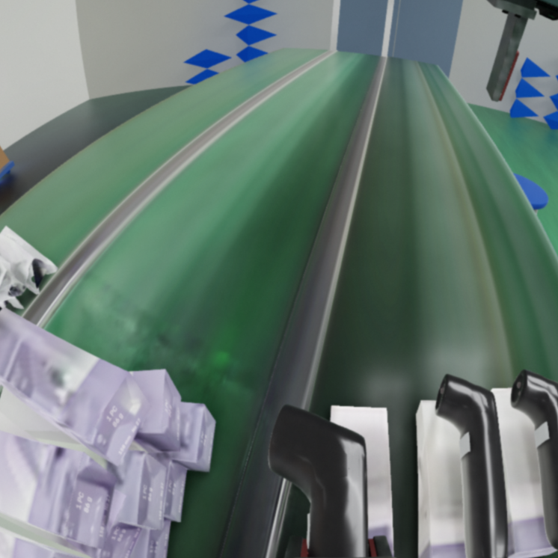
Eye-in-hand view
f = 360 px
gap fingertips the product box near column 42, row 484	159 mm
